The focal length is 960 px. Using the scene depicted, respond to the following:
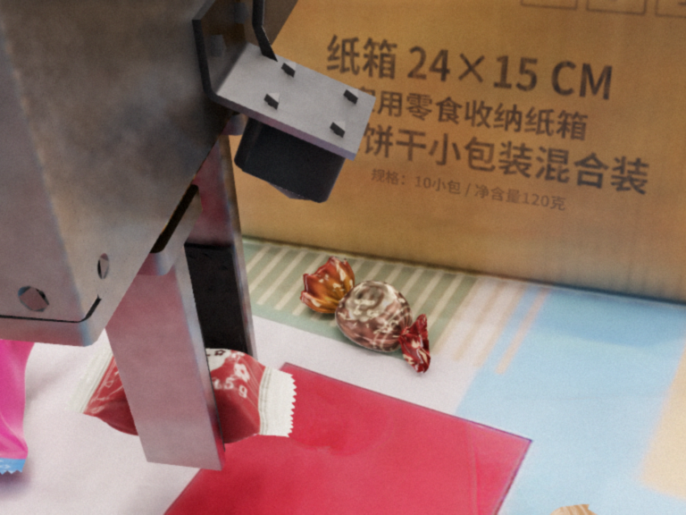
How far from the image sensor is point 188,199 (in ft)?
0.71

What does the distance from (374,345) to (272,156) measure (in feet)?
0.52

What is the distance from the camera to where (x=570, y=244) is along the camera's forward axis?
0.37 metres

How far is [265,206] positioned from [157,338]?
0.17 metres

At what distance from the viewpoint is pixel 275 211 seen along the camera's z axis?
0.41 m

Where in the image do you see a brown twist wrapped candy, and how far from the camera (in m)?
(364, 322), 0.364 m

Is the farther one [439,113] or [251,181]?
[251,181]

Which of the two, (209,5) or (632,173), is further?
(632,173)

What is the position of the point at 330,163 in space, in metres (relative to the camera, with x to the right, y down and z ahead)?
(-0.003, -0.021, 0.216)

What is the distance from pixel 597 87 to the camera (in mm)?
327

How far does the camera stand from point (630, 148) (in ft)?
1.10

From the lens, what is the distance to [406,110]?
0.36 meters

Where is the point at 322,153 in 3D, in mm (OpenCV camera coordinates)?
(-5, -23, 215)

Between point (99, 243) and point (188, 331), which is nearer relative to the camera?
point (99, 243)

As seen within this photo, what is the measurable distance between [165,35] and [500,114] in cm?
18.4

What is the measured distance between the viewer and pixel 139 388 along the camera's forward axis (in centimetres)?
25.8

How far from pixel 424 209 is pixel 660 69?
0.11 metres

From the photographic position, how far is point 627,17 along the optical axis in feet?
1.01
